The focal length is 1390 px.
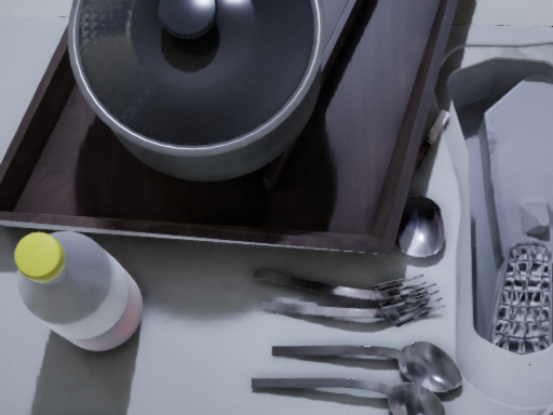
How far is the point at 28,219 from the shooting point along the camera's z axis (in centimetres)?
113.8

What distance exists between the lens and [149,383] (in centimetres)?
115.9

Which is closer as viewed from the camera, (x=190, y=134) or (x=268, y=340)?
(x=190, y=134)

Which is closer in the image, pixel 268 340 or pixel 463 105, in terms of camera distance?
pixel 268 340

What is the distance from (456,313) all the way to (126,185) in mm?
301

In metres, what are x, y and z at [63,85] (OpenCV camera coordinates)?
(-0.183, -0.104, 1.190)

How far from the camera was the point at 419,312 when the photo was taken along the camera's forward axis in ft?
3.795

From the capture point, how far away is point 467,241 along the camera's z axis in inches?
46.28

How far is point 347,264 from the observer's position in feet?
3.847

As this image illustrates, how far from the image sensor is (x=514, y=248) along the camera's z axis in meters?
1.181

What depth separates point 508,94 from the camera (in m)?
1.228

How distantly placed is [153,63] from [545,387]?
1.378 ft

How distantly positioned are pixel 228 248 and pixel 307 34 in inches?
8.68

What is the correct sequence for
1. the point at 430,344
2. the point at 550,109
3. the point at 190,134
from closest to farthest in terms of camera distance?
the point at 190,134
the point at 430,344
the point at 550,109

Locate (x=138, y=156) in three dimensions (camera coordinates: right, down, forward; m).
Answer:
(-0.112, -0.042, 1.123)

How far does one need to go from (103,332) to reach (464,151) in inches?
13.75

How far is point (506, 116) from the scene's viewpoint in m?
1.224
